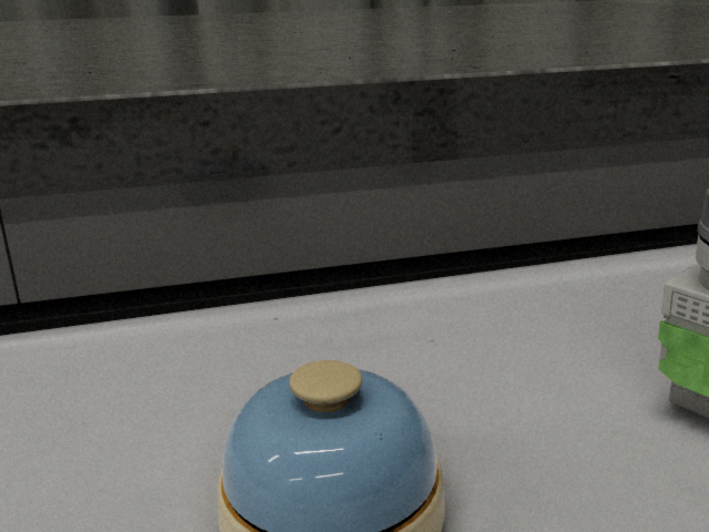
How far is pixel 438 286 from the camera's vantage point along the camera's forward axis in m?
0.343

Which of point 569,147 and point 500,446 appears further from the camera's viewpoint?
point 569,147

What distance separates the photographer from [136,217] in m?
0.322

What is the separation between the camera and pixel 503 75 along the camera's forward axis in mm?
318

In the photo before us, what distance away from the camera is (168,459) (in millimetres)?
227

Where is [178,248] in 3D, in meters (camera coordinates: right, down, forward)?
(-0.079, -0.008, 0.332)

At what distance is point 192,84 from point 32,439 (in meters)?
0.150

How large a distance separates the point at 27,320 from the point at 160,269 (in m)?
0.062

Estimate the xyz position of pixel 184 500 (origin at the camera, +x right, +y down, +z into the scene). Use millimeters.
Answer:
(-48, 67, 209)

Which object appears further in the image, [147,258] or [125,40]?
[125,40]

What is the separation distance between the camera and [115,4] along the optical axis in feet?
2.810

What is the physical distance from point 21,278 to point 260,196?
109 mm

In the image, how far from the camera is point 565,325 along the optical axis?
30.4cm

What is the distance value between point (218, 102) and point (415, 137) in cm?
8.5

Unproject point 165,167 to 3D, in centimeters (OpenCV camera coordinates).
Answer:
(-7.6, -3.9, 29.5)

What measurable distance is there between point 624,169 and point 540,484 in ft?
0.711

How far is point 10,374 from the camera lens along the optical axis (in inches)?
11.01

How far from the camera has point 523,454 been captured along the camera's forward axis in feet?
0.736

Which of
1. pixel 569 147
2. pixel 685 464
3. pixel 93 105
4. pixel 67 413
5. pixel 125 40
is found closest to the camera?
pixel 685 464

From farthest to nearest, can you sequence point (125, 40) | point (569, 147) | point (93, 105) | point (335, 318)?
point (125, 40) → point (569, 147) → point (335, 318) → point (93, 105)

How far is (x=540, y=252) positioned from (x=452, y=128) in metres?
0.103

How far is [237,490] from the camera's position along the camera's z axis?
18.0 centimetres

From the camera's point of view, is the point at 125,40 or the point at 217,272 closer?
the point at 217,272
